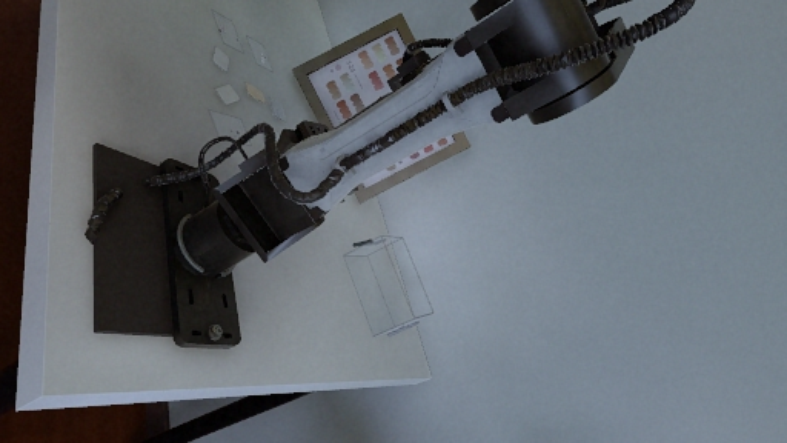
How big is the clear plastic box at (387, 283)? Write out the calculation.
Physical size ≈ 14.5 cm
Endpoints: (371, 238), (405, 330)
Apparent size = sqrt((405 - 371)^2 + (330 - 238)^2) = 98 px
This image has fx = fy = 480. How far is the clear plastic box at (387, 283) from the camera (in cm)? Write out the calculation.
Distance from the camera = focal length * physical size / apparent size = 480 * 14.5 / 98 = 71.0 cm
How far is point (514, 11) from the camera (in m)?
0.29
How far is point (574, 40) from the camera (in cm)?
29.3
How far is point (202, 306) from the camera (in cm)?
44.5
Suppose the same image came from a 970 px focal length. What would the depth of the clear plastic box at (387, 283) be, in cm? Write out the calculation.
Distance from the camera = focal length * physical size / apparent size = 970 * 14.5 / 98 = 143.5 cm
